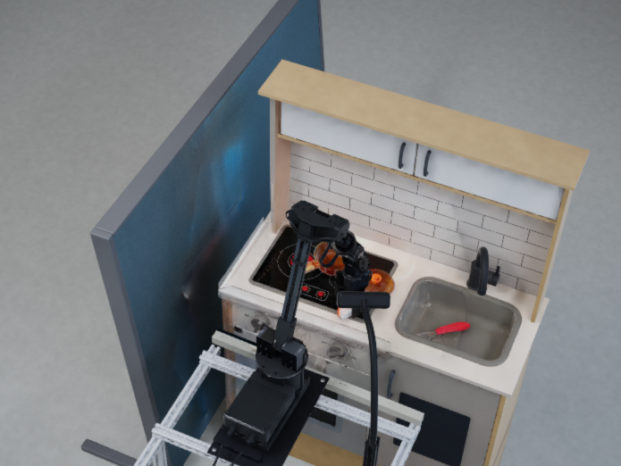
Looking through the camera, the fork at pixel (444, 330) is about 2.4 metres away.
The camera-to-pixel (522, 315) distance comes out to 2.4 metres.
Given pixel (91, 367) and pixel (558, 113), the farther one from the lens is pixel (558, 113).
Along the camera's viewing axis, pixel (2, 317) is 3.2 metres out.
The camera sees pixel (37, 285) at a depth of 3.3 metres.
